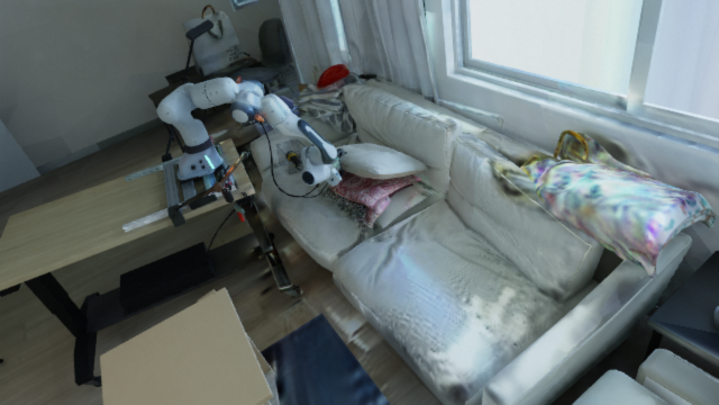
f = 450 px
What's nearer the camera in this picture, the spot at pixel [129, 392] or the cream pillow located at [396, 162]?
The spot at pixel [129, 392]
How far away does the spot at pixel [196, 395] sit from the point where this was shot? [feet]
Roughly 3.4 feet
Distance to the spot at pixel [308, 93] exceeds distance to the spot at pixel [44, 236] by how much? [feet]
Roughly 2.8 feet
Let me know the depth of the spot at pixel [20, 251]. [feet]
Roughly 6.5 feet
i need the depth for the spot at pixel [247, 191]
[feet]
Roughly 6.7 feet
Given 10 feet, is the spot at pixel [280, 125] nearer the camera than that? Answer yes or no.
Yes
